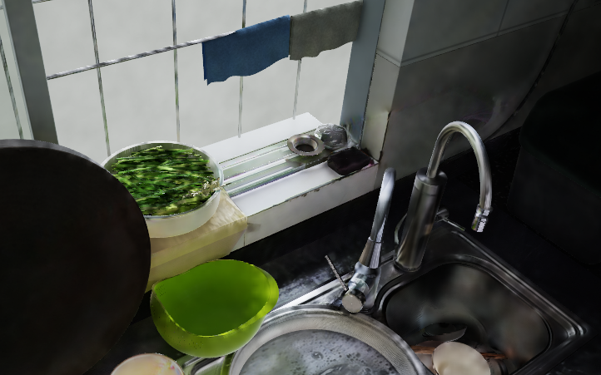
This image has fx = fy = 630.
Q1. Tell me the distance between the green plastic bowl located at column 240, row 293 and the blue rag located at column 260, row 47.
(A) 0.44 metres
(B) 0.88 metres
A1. A

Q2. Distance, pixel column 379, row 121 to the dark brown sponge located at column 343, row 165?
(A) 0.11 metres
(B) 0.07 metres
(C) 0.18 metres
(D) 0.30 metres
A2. A

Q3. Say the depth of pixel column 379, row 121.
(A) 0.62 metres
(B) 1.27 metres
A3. B

